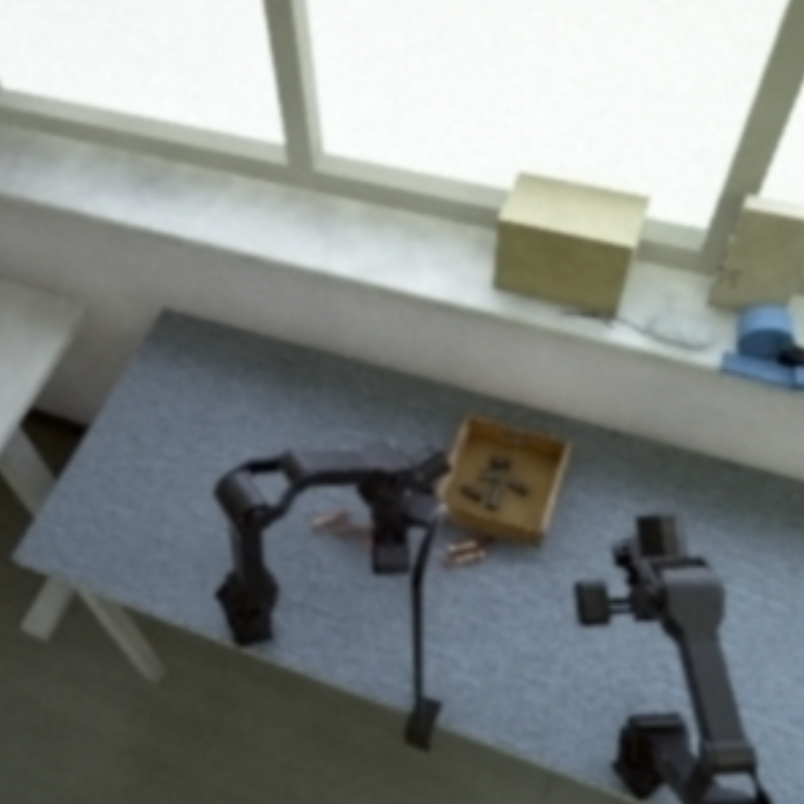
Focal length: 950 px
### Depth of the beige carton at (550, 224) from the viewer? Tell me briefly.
Its depth is about 1.40 meters.

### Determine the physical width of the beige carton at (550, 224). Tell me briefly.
roughly 0.20 meters

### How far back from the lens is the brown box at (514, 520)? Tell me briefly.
About 1.62 meters from the camera.

